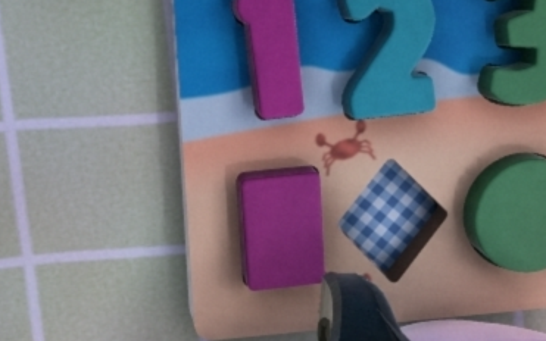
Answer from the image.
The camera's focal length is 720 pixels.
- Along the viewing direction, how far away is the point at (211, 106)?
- 19.4 cm.
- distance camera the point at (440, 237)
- 21.0 cm.
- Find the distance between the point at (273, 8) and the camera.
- 18.6 cm.
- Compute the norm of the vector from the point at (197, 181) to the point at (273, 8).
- 5.1 cm.
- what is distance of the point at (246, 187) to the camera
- 19.3 cm.
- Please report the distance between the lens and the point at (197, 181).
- 19.6 cm.
